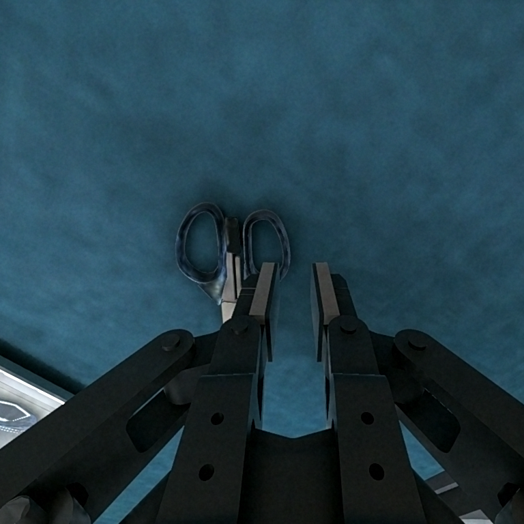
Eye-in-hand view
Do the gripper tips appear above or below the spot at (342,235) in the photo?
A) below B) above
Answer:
A)
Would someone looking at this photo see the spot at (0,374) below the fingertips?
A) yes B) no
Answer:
A)
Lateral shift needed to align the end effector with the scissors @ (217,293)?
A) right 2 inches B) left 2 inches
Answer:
B)
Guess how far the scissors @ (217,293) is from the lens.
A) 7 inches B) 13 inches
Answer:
A)
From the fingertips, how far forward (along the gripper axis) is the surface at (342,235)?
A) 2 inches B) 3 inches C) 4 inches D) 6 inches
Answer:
A)
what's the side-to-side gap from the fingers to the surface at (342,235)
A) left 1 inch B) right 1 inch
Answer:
B)
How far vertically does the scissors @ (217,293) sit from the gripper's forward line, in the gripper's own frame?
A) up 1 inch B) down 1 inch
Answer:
B)
